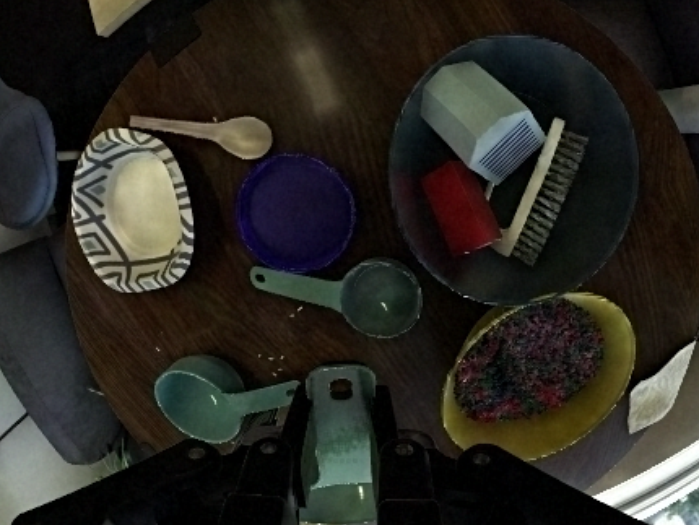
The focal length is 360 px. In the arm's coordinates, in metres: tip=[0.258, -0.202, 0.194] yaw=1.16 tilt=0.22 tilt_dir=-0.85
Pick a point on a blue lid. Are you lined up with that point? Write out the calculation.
Blue lid: at (290, 221)
Going straight down, the gripper lands at: (369, 263)
Error right in the image ≈ -0.064 m
Error up in the image ≈ 0.030 m
Image right, in the arm's axes = (cos(yaw), sin(yaw)) = (cos(1.16), sin(1.16)) = (0.399, 0.917)
Image up, in the arm's axes = (-sin(yaw), cos(yaw)) = (-0.917, 0.399)
Move = error right · image right + error up · image up = -0.064 · (0.399, 0.917) + 0.030 · (-0.917, 0.399) = (-0.053, -0.047) m
Target = tip + move = (0.258, -0.202) + (-0.053, -0.047) = (0.205, -0.249) m
Length of the move = √((-0.053)² + (-0.047)²) = 0.071 m
Lined up (within 0.02 m)? 0.071 ≥ 0.02, so no
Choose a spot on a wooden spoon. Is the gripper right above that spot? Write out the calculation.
Wooden spoon: at (244, 138)
Going straight down, the gripper lands at: (369, 263)
Error right in the image ≈ -0.101 m
Error up in the image ≈ 0.099 m
Image right, in the arm's axes = (cos(yaw), sin(yaw)) = (cos(1.16), sin(1.16)) = (0.399, 0.917)
Image up, in the arm's axes = (-sin(yaw), cos(yaw)) = (-0.917, 0.399)
Move = error right · image right + error up · image up = -0.101 · (0.399, 0.917) + 0.099 · (-0.917, 0.399) = (-0.131, -0.053) m
Target = tip + move = (0.258, -0.202) + (-0.131, -0.053) = (0.127, -0.255) m
Length of the move = √((-0.131)² + (-0.053)²) = 0.141 m
Lined up (within 0.02 m)? 0.141 ≥ 0.02, so no
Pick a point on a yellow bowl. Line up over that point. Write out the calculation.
Yellow bowl: at (620, 338)
Going straight down, the gripper lands at: (369, 263)
Error right in the image ≈ 0.217 m
Error up in the image ≈ -0.047 m
Image right, in the arm's axes = (cos(yaw), sin(yaw)) = (cos(1.16), sin(1.16)) = (0.399, 0.917)
Image up, in the arm's axes = (-sin(yaw), cos(yaw)) = (-0.917, 0.399)
Move = error right · image right + error up · image up = 0.217 · (0.399, 0.917) + (-0.047) · (-0.917, 0.399) = (0.130, 0.180) m
Target = tip + move = (0.258, -0.202) + (0.130, 0.180) = (0.388, -0.022) m
Length of the move = √(0.130² + 0.180²) = 0.222 m
Lined up already (within 0.02 m)? 0.222 ≥ 0.02, so no
